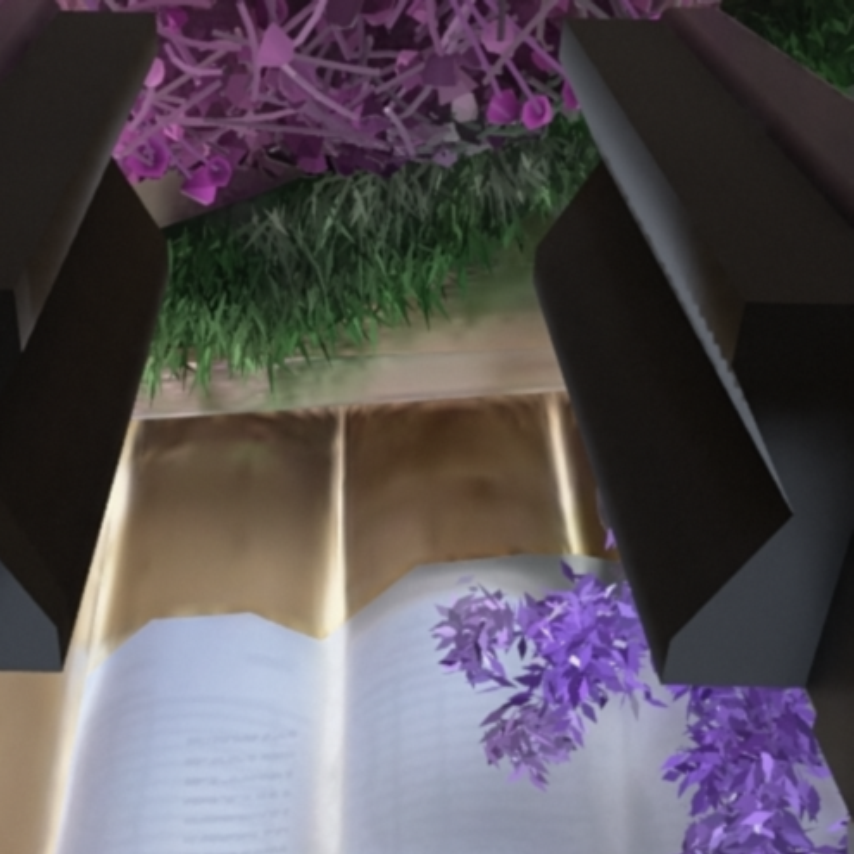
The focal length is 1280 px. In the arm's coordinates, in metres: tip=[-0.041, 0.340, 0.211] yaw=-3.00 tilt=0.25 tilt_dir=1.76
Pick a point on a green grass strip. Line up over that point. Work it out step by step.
Green grass strip: at (245, 283)
Where the gripper would land: above the image
Gap right in the image ≈ -0.021 m
Gap up in the image ≈ -0.163 m
Image right, in the arm's axes = (cos(yaw), sin(yaw)) = (cos(-3.00), sin(-3.00)) = (-0.990, -0.141)
Image up, in the arm's axes = (-sin(yaw), cos(yaw)) = (0.141, -0.990)
Move = gap right × image right + gap up × image up = -0.021 × (-0.990, -0.141) + (-0.163) × (0.141, -0.990) = (-0.002, 0.164) m
Target = tip + move = (-0.041, 0.340) + (-0.002, 0.164) = (-0.043, 0.504) m
Length of the move = √((-0.002)² + 0.164²) = 0.164 m
Lined up before the move (within 0.02 m)? 0.164 ≥ 0.02, so no
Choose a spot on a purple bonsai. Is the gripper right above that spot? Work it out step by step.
Purple bonsai: at (747, 744)
Where the gripper would land: above the image
Gap right in the image ≈ 0.074 m
Gap up in the image ≈ -0.132 m
Image right, in the arm's axes = (cos(yaw), sin(yaw)) = (cos(-3.00), sin(-3.00)) = (-0.990, -0.141)
Image up, in the arm's axes = (-sin(yaw), cos(yaw)) = (0.141, -0.990)
Move = gap right × image right + gap up × image up = 0.074 × (-0.990, -0.141) + (-0.132) × (0.141, -0.990) = (-0.092, 0.120) m
Target = tip + move = (-0.041, 0.340) + (-0.092, 0.120) = (-0.133, 0.460) m
Length of the move = √((-0.092)² + 0.120²) = 0.151 m
Lined up (within 0.02 m)? 0.151 ≥ 0.02, so no
